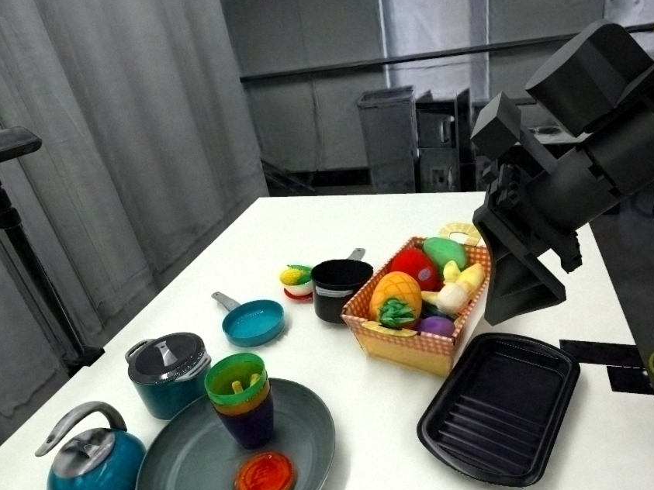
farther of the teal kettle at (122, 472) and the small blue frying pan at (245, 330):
The small blue frying pan.
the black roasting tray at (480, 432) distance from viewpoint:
59.3 centimeters.
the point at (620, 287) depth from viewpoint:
199.4 centimeters.
